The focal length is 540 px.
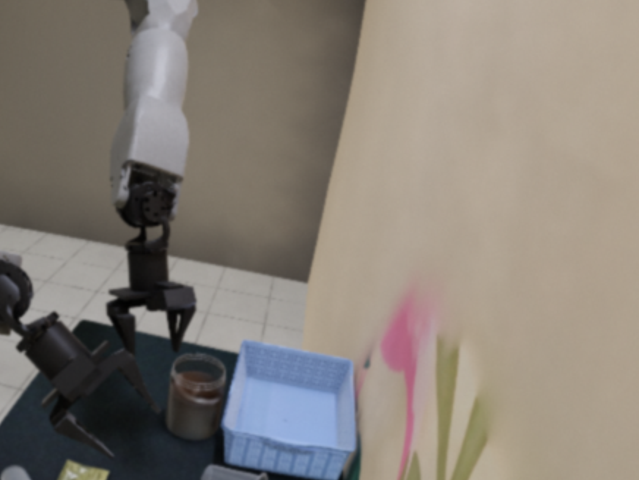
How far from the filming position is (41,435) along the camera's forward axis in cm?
73.9

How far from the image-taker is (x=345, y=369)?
102.6cm

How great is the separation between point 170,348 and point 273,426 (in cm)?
29.4

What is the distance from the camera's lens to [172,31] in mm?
836

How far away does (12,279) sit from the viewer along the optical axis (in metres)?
0.503

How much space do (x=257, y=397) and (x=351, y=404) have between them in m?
0.187

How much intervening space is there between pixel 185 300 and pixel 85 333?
1.637ft

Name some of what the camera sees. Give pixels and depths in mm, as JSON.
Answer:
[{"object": "blue plastic basket", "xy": [285, 400], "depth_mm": 985}]

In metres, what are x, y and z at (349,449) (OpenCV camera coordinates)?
(0.054, 0.315, 0.782)

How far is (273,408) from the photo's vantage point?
3.124ft

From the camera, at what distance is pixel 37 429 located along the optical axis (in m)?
0.747

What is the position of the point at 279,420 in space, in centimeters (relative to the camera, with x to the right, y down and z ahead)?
(-6.6, 32.0, 92.5)

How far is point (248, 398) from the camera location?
3.161ft

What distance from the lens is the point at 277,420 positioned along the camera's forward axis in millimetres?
924
